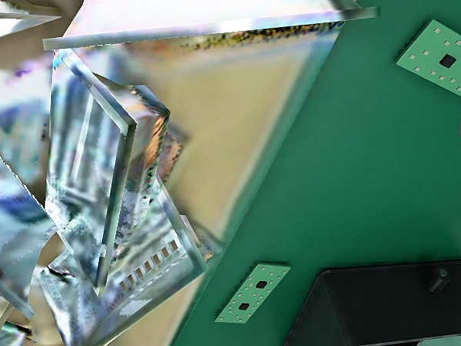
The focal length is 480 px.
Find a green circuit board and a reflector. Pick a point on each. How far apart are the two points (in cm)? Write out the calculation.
Green circuit board: pixel (435, 57), depth ≈ 15.1 cm
Reflector: pixel (86, 186), depth ≈ 14.4 cm
Gap in the image plane ≈ 11.4 cm
Depth gap = 15.1 − 14.4 = 0.7 cm
Straight-line distance = √(gap in the image plane² + depth gap²) = √(11.4² + 0.7²) = 11.4 cm
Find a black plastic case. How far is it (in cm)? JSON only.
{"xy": [411, 290], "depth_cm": 22.2}
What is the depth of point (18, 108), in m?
0.127
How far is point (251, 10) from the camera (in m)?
0.093
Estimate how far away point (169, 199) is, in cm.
14.8
